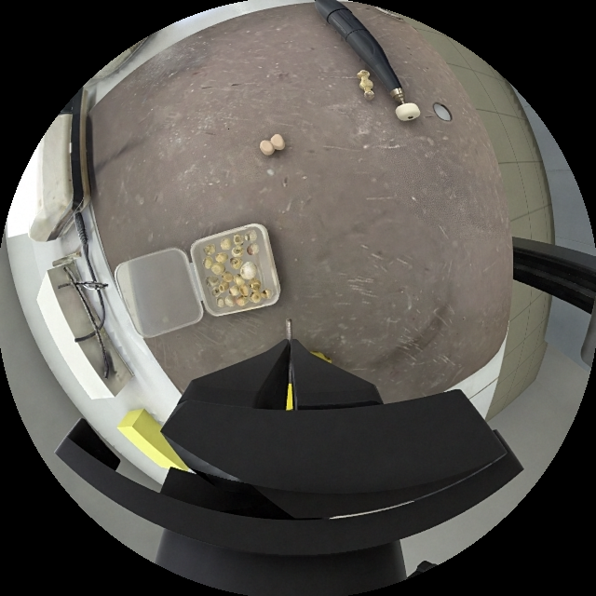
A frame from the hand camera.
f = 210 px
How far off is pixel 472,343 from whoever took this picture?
~18.3 cm
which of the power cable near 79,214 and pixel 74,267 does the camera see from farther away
Pixel 74,267
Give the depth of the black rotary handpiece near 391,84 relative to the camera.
~9.0 cm
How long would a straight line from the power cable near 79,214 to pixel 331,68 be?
~28.7 cm
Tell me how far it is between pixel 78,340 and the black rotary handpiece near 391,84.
~38.3 cm
